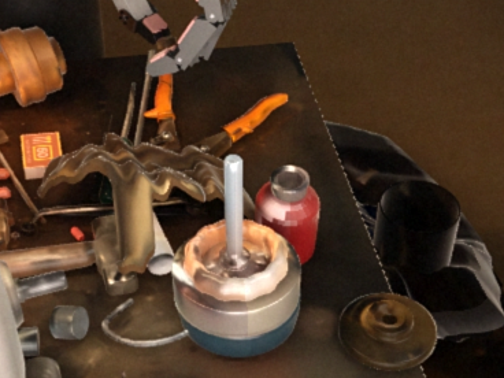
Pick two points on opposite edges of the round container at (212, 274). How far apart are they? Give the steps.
True size: about 10.9 cm
Edges: (173, 298), (279, 235)
Apparent size = sqrt((279 - 173)^2 + (298 - 235)^2) = 123 px
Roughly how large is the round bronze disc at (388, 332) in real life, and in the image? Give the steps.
True size: about 9.2 cm
Edges: (338, 332), (436, 332)
Apparent size = 436 - 338 = 98 px
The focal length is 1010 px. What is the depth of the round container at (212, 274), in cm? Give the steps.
Depth = focal length * true size / apparent size = 1010 * 10.9 / 123 = 89.5 cm
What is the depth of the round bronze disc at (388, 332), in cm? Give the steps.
Depth = focal length * true size / apparent size = 1010 * 9.2 / 98 = 94.8 cm
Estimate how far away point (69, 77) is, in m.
1.209
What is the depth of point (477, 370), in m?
1.918
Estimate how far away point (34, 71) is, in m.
1.120
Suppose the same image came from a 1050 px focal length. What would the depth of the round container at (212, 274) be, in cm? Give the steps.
Depth = focal length * true size / apparent size = 1050 * 10.9 / 123 = 93.0 cm
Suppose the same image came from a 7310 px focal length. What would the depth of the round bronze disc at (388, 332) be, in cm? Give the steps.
Depth = focal length * true size / apparent size = 7310 * 9.2 / 98 = 686.2 cm
